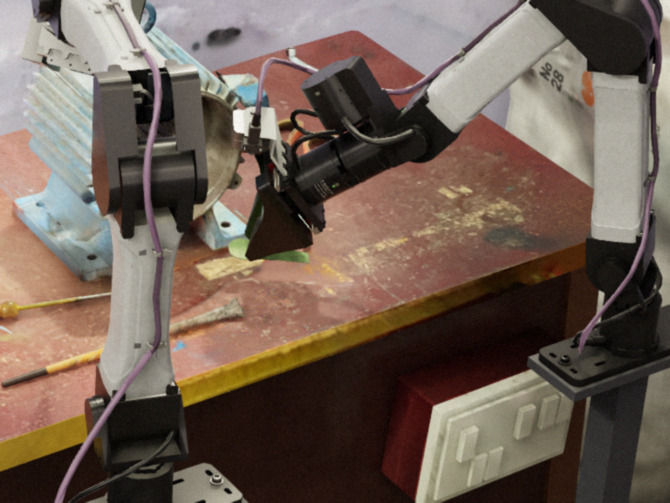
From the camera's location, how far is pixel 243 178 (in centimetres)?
295.1

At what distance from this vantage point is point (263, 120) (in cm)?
263.7

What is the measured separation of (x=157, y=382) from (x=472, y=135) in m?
0.93

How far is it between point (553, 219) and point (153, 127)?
0.91 metres

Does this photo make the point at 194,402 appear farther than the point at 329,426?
No

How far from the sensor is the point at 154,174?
84.01 inches

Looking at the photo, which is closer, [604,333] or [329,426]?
[604,333]

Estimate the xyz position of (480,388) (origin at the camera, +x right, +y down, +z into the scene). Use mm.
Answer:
(171, 161, 2875)

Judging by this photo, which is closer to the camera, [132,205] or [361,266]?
[132,205]

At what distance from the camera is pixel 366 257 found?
110.63 inches

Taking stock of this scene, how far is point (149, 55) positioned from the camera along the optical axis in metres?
2.15

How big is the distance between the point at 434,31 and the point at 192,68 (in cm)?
182.6

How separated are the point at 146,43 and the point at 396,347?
2.523ft

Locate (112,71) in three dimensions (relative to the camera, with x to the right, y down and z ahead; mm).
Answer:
(-194, -157, 2131)

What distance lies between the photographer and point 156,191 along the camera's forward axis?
213.9 cm

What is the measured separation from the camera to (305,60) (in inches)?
127.58

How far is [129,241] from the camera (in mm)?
2165
